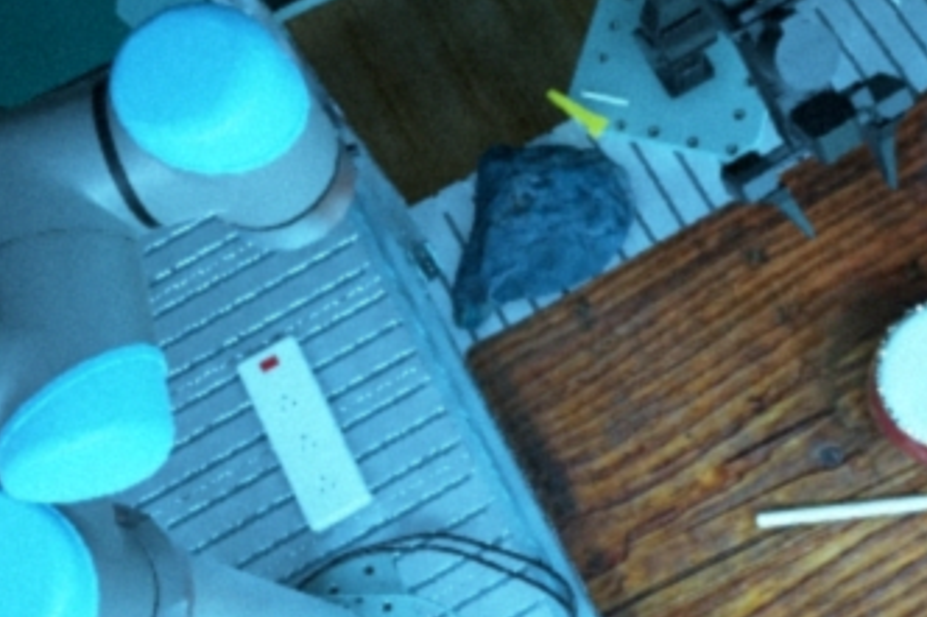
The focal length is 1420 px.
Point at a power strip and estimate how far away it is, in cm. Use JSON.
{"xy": [275, 397], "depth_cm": 159.8}
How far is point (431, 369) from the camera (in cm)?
159.2
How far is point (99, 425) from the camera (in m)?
0.594
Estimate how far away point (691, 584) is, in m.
1.545
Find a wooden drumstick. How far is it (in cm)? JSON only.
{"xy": [791, 515], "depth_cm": 153.6}
